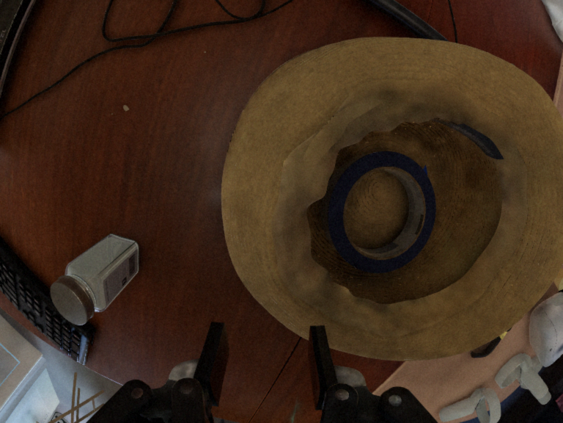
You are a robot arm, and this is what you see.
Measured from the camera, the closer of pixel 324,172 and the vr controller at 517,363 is pixel 324,172.
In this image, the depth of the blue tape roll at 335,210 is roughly 20.5 centimeters.
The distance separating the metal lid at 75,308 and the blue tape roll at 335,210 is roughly 23.0 centimeters.
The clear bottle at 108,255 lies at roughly 20.7 centimeters from the camera.
